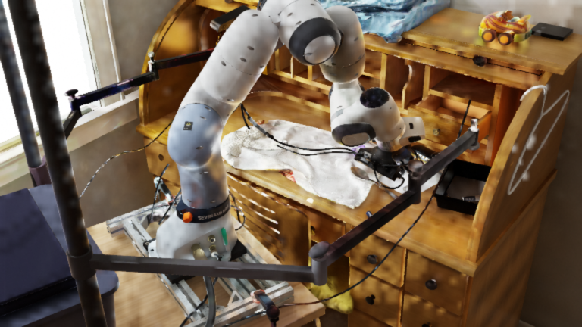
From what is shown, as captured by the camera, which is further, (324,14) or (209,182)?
(209,182)

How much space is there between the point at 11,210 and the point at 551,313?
178.0cm

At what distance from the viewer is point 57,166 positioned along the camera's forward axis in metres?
1.00

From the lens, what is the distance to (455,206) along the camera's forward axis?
5.929 ft

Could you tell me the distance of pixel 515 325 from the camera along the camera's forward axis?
231.5 centimetres

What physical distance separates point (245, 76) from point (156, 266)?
1.520 feet

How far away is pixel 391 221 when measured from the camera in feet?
5.91

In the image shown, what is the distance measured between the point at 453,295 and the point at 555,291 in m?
0.71

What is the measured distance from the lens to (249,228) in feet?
6.71

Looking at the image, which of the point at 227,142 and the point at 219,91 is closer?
the point at 219,91

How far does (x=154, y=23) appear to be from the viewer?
7.616ft

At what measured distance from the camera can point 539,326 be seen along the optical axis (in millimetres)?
2358

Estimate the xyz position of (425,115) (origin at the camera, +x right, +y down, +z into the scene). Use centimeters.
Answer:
(36.8, -13.2, 182.1)

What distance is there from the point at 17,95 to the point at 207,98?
449mm

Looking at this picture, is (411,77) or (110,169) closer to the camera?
(411,77)

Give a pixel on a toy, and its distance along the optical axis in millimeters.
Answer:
(517, 28), 1712 millimeters

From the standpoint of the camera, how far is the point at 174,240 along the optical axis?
156.6cm

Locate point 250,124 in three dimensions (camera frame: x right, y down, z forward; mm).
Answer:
(-139, -134, 2281)
